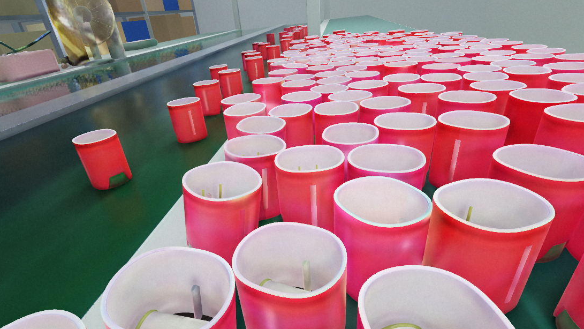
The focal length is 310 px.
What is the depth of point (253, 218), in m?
0.121
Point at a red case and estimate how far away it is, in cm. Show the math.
Pixel: (113, 162)
Endpoints: (92, 131), (113, 188)
Size in pixels = √((113 - 92)² + (188 - 131)²) = 61 px
Real size ≈ 4.6 cm
Distance = focal length · real size / size in pixels = 310 · 4.6 / 61 = 23.4 cm
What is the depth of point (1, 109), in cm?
54.0
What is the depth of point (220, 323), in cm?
6.7
